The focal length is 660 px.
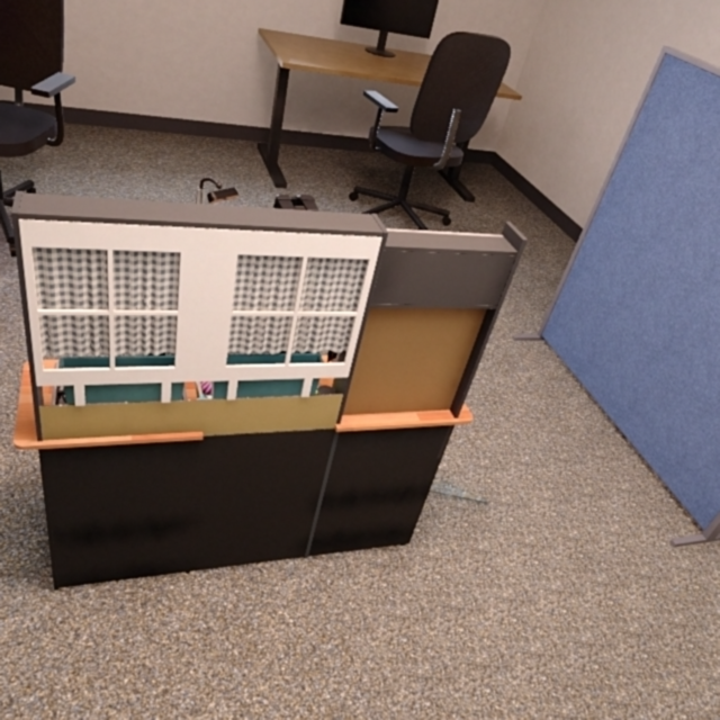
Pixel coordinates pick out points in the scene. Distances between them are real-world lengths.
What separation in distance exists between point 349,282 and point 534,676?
119.0 centimetres

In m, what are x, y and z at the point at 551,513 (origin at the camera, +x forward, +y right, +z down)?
(2.284, 0.660, 0.528)

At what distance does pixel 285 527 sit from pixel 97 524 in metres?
0.48

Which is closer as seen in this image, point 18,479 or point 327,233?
point 327,233

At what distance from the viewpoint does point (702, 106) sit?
229.4cm

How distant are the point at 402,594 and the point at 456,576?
19.1 centimetres

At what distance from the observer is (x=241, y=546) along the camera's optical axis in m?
1.81

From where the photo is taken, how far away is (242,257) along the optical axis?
1.28 meters

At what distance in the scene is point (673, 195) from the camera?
242.0 centimetres

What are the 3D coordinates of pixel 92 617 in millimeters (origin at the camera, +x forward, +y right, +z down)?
(1667, -670, 645)

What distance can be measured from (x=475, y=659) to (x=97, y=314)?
1.31 metres

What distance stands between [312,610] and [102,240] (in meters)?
1.14

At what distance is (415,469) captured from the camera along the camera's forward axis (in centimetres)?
182.4

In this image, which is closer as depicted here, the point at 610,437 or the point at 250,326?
the point at 250,326

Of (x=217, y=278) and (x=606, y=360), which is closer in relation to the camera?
(x=217, y=278)

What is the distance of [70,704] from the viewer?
4.905ft

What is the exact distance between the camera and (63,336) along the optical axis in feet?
4.19

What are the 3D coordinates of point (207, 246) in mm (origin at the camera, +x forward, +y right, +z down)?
(1231, -282, -209)

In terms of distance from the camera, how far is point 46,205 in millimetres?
1134

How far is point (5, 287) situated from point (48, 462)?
1546 millimetres

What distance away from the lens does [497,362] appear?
117.01 inches

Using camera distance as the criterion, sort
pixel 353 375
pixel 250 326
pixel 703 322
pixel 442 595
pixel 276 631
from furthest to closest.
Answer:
pixel 703 322, pixel 442 595, pixel 276 631, pixel 353 375, pixel 250 326

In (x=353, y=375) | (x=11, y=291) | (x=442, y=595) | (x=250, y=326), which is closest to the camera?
(x=250, y=326)
